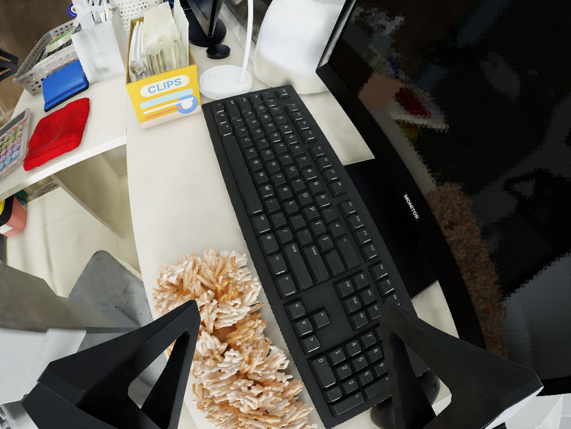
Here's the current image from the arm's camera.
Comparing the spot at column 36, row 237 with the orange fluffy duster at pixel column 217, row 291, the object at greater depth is the spot at column 36, row 237.
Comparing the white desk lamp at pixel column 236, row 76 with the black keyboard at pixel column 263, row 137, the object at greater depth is the white desk lamp.
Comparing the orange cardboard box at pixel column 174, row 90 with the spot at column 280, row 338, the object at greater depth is the orange cardboard box at pixel column 174, row 90.
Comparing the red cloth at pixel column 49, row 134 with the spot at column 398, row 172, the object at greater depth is the red cloth at pixel column 49, row 134.
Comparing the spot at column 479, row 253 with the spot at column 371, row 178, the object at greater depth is the spot at column 371, row 178.
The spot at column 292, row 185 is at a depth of 28.8 cm.
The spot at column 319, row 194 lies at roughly 29.3 cm from the camera.
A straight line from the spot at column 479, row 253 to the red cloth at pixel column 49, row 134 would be 61.2 cm long.
